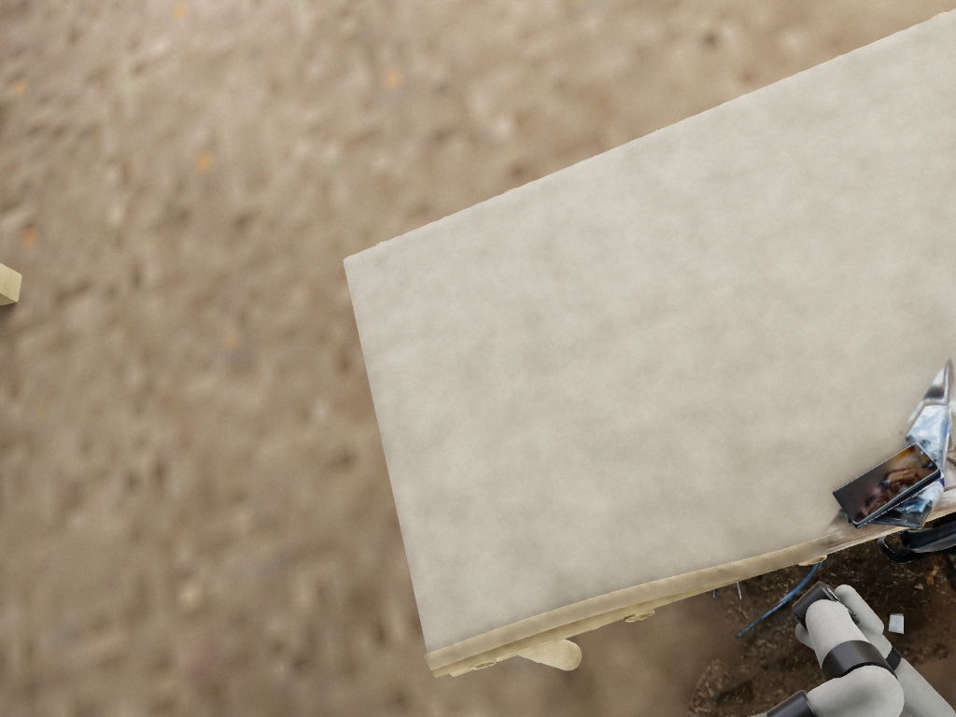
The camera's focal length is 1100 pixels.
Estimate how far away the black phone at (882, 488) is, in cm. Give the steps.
Real span ≈ 16.1 cm
Edge pixels: (844, 511), (931, 459)
Span in the image = √((931 - 844)² + (511 - 459)²) = 101 px
Depth = focal length · real span / span in the image = 1100 · 16.1 / 101 = 175.3 cm
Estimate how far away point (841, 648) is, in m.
1.524
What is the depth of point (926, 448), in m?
1.783
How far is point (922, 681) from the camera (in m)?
1.725
